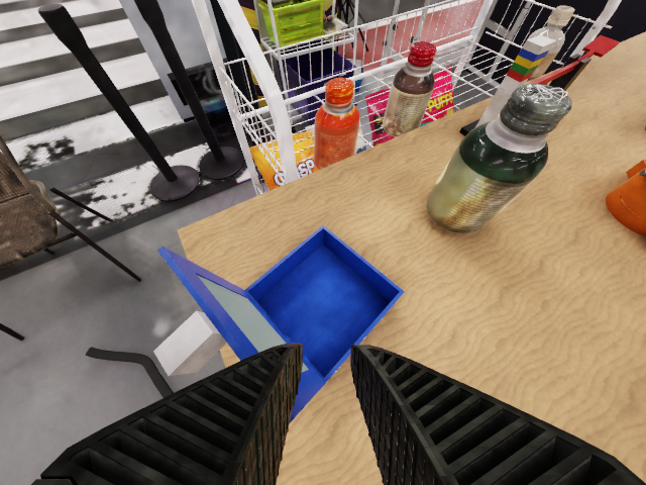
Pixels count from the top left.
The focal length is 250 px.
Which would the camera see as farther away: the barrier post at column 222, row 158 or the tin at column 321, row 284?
barrier post
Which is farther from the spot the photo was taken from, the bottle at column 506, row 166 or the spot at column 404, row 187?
spot at column 404, row 187
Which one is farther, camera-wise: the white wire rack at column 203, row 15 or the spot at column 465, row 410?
white wire rack at column 203, row 15
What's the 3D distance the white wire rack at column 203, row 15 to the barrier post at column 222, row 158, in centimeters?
134.9
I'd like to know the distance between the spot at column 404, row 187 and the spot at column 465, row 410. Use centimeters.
29.2
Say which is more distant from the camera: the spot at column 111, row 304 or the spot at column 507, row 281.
spot at column 111, row 304
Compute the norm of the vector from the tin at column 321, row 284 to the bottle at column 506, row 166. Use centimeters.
18.0
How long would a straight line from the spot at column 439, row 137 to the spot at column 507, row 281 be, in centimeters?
21.8
